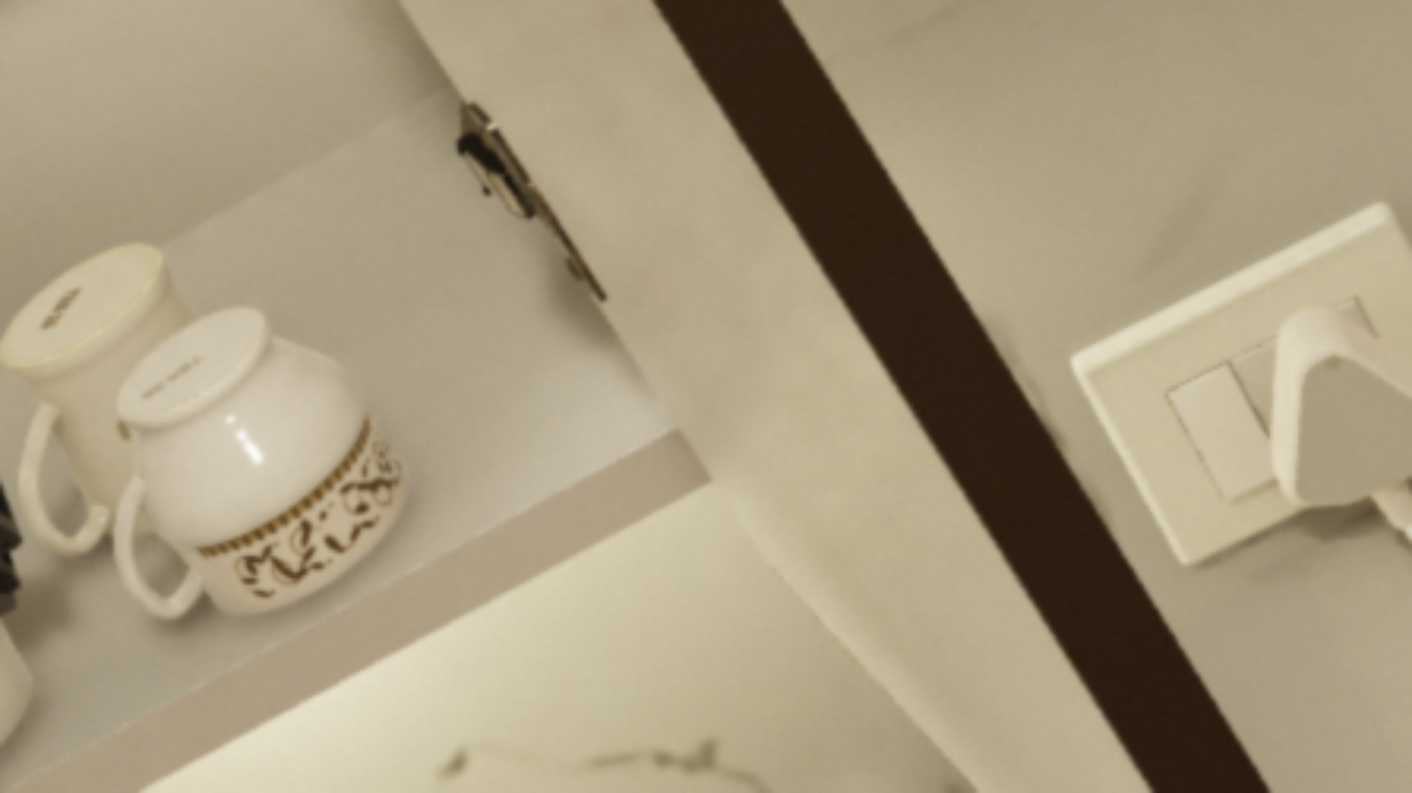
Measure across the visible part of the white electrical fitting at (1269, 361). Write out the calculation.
Actual span ≈ 8.3 cm
Edges: (1228, 278), (1341, 505)
Span in pixels = √((1341 - 1228)² + (505 - 278)²) = 254 px
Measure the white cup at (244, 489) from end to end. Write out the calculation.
Actual span ≈ 8.2 cm
Edges: (160, 344), (306, 597)
Span in pixels = √((306 - 160)² + (597 - 344)²) = 292 px
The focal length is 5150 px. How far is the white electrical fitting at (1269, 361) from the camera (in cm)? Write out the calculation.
Distance = focal length × actual span / span in pixels = 5150 × 8.3 / 254 = 168.3 cm
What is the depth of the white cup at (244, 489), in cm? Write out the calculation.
Distance = focal length × actual span / span in pixels = 5150 × 8.2 / 292 = 144.6 cm
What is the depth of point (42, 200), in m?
1.658
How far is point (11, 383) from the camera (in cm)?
163.8
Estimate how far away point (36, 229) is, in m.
1.662
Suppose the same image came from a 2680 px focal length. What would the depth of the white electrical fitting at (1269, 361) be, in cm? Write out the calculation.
Distance = focal length × actual span / span in pixels = 2680 × 8.3 / 254 = 87.6 cm
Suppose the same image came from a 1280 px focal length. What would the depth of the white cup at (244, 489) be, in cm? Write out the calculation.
Distance = focal length × actual span / span in pixels = 1280 × 8.2 / 292 = 35.9 cm
